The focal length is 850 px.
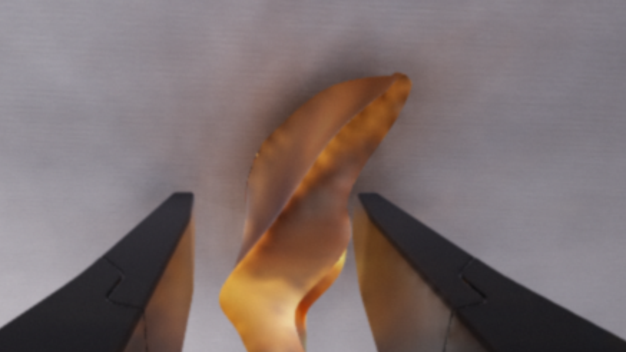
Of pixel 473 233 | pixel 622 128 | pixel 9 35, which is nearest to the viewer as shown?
pixel 9 35

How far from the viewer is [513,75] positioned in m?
0.15

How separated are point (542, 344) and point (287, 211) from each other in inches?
1.92

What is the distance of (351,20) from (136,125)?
4.4 centimetres

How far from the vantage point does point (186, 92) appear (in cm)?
14.5

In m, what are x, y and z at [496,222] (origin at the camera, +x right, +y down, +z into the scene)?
(0.038, 0.010, 0.183)

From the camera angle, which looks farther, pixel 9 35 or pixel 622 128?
pixel 622 128

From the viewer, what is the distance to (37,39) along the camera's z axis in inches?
5.25

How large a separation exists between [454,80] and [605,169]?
0.04 m

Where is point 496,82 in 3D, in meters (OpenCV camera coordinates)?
(0.031, -0.016, 0.149)

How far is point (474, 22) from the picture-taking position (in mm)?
138

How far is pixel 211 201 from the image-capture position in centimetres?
17.1

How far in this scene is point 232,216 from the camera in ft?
0.58

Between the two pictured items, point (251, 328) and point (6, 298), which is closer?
point (251, 328)

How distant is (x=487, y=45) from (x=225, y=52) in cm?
4.3

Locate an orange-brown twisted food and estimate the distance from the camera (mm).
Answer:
(281, 256), 151 mm

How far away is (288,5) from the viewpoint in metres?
0.13

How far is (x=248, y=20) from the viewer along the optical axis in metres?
0.13
